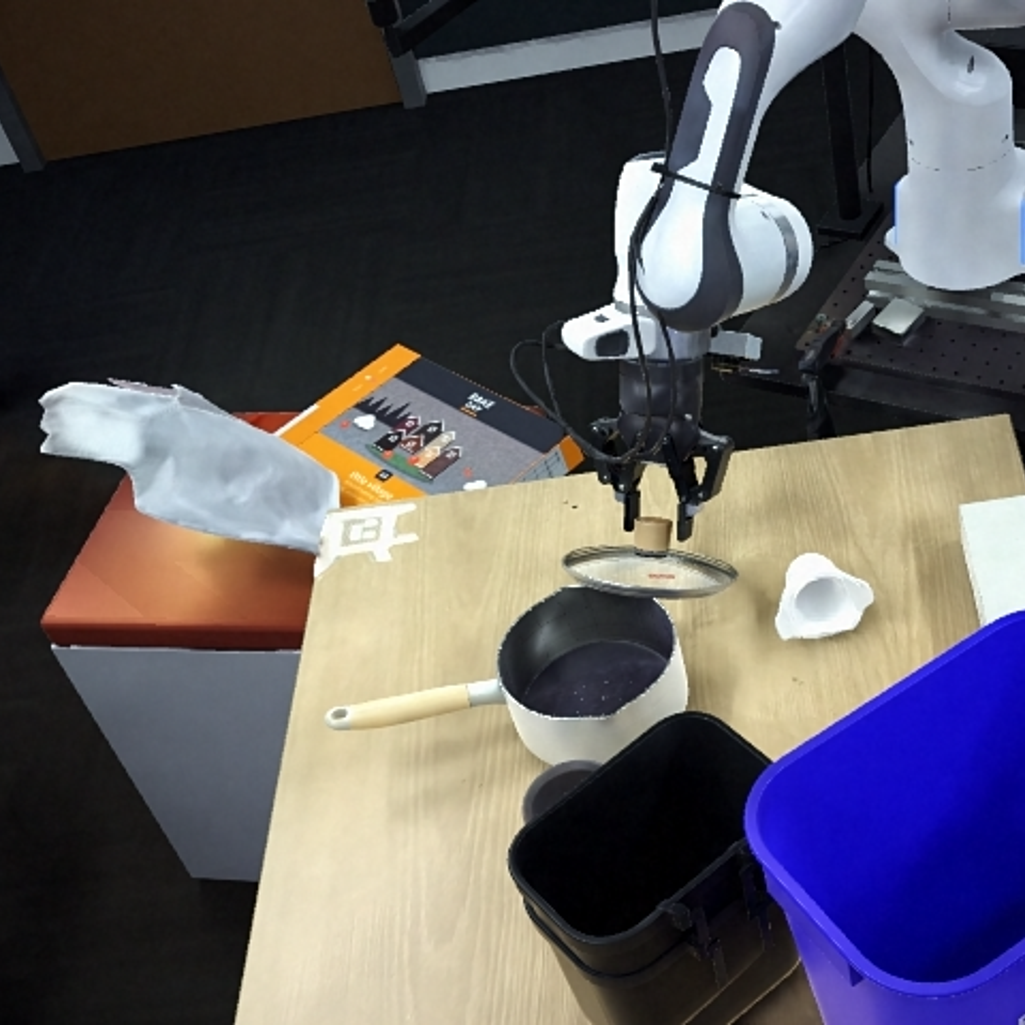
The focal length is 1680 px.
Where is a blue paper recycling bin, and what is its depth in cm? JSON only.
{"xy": [887, 853], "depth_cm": 118.4}
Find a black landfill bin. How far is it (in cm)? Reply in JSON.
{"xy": [780, 932], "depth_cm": 124.9}
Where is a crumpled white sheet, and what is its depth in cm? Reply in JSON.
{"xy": [259, 472], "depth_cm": 191.5}
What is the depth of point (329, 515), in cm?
181.0
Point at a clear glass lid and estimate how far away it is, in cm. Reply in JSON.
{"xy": [652, 577], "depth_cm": 152.7}
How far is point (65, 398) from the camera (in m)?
1.837
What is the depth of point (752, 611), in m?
1.599
